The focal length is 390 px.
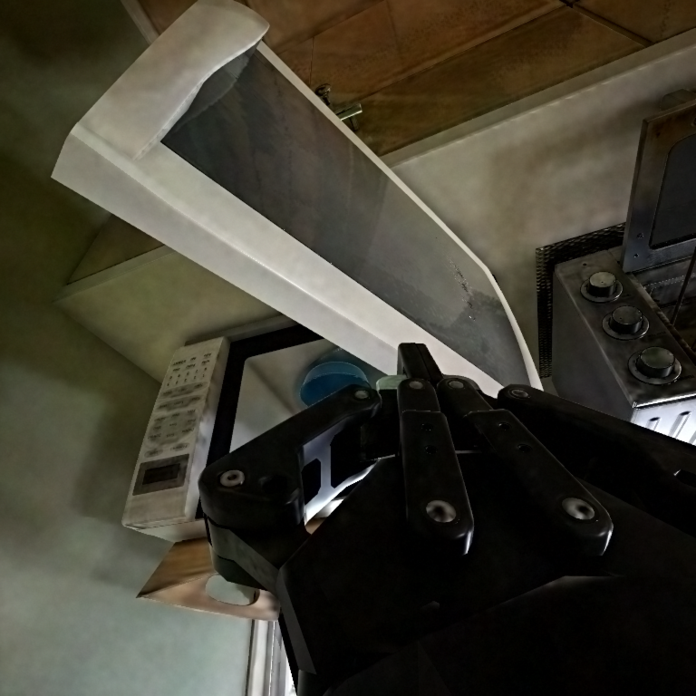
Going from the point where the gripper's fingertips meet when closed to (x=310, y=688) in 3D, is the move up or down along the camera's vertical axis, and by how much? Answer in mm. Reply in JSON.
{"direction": "down", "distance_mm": 38}

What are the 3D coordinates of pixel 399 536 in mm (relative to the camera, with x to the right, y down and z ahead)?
(10, 36, 73)

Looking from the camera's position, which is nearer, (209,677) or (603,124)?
(603,124)

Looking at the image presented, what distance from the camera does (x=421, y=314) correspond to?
0.28m

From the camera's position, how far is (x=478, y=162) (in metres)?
0.46

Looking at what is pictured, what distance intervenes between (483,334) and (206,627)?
0.74 metres

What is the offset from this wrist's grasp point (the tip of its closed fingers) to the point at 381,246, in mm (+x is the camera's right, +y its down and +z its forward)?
(-3, -80, 111)

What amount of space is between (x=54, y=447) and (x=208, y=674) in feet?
1.62

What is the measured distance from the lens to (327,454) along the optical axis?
0.350 ft

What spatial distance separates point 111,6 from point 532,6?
0.98 meters

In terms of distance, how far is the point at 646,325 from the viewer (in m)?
0.44

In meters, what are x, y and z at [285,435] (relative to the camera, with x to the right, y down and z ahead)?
(-0.016, 0.022, 0.099)

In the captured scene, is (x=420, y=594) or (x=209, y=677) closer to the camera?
(x=420, y=594)

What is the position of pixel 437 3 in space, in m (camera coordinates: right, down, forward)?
(0.178, -0.687, 0.778)

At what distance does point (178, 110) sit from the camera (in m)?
0.17

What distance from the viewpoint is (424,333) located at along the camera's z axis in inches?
10.66

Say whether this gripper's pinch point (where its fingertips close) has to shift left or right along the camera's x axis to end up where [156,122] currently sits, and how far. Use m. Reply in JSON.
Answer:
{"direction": "left", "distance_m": 0.107}

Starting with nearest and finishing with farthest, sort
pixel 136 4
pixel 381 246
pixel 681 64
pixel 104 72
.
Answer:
pixel 381 246 < pixel 681 64 < pixel 104 72 < pixel 136 4

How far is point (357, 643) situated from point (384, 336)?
7.21 inches

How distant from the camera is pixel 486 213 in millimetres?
509

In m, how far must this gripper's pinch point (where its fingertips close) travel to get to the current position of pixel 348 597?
0.12

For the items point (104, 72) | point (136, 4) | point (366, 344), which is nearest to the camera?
point (366, 344)

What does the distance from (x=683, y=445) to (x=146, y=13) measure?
146.8cm

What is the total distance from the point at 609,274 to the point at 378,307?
1.269 ft

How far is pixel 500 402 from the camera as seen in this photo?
4.77 inches

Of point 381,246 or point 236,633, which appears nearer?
point 381,246

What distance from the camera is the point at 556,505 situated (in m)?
0.07
